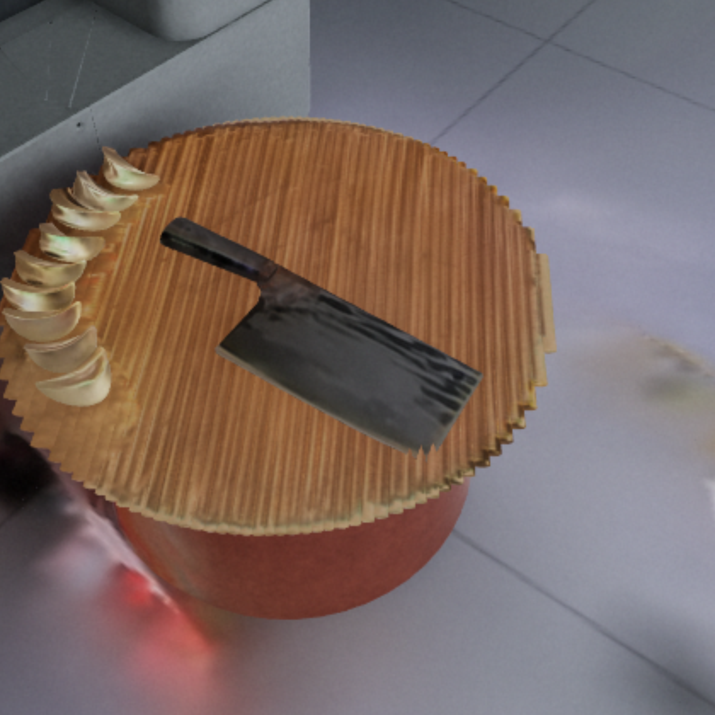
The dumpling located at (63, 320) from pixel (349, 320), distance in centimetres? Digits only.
22.1
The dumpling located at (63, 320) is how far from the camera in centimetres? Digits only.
70.4
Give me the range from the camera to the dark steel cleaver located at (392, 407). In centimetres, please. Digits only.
67.9
